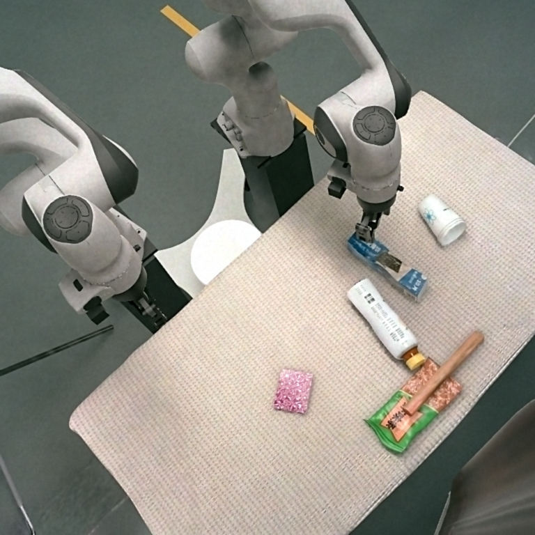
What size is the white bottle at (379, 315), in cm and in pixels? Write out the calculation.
Physical size ≈ 19.6 cm
Opposite edges: (354, 284), (412, 356)
Size in pixels = √((412 − 354)² + (356 − 284)²) = 92 px
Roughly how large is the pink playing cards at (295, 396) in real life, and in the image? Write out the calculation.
Physical size ≈ 8.5 cm
Opposite edges: (293, 410), (300, 372)
Size in pixels = √((300 − 293)² + (410 − 372)²) = 39 px
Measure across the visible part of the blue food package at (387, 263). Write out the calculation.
Physical size ≈ 20.6 cm
Opposite edges: (351, 236), (424, 291)
Size in pixels = √((424 − 351)² + (291 − 236)²) = 91 px
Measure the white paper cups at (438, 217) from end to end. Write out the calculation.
Physical size ≈ 11.6 cm
Opposite edges: (422, 201), (458, 237)
Size in pixels = √((458 − 422)² + (237 − 201)²) = 51 px
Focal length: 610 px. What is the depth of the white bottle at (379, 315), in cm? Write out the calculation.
Distance from the camera = focal length × physical size ÷ size in pixels = 610 × 19.6 ÷ 92 = 130.0 cm
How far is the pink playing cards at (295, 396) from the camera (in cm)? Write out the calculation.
Distance from the camera = focal length × physical size ÷ size in pixels = 610 × 8.5 ÷ 39 = 132.9 cm
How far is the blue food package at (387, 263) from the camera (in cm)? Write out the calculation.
Distance from the camera = focal length × physical size ÷ size in pixels = 610 × 20.6 ÷ 91 = 138.1 cm
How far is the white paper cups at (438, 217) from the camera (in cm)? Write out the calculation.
Distance from the camera = focal length × physical size ÷ size in pixels = 610 × 11.6 ÷ 51 = 138.7 cm
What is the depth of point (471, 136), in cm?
151.3
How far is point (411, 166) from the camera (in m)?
1.506
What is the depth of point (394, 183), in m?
1.079
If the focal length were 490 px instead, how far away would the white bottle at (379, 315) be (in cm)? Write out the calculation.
Distance from the camera = focal length × physical size ÷ size in pixels = 490 × 19.6 ÷ 92 = 104.4 cm
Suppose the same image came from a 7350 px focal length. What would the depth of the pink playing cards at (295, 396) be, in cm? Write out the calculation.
Distance from the camera = focal length × physical size ÷ size in pixels = 7350 × 8.5 ÷ 39 = 1601.9 cm
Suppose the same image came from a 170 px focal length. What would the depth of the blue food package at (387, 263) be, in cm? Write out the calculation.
Distance from the camera = focal length × physical size ÷ size in pixels = 170 × 20.6 ÷ 91 = 38.5 cm
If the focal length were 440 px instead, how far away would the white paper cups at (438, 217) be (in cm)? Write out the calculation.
Distance from the camera = focal length × physical size ÷ size in pixels = 440 × 11.6 ÷ 51 = 100.1 cm
